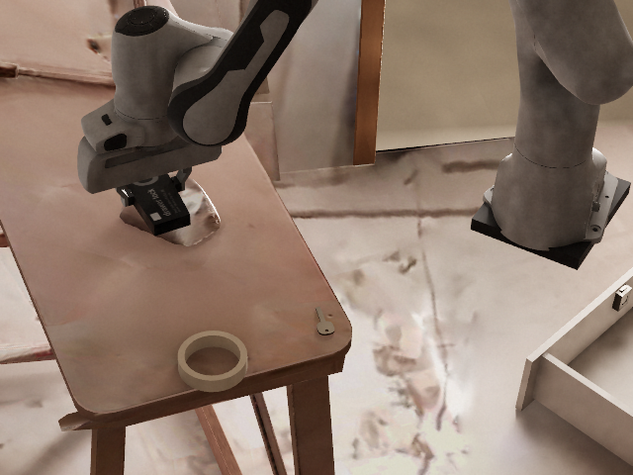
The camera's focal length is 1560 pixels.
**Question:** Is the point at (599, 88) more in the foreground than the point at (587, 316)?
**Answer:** yes

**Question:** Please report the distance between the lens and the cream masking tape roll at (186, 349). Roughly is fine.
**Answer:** about 2.1 metres

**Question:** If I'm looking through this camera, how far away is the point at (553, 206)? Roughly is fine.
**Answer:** about 2.2 metres

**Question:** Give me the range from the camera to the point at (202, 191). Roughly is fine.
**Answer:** about 2.3 metres

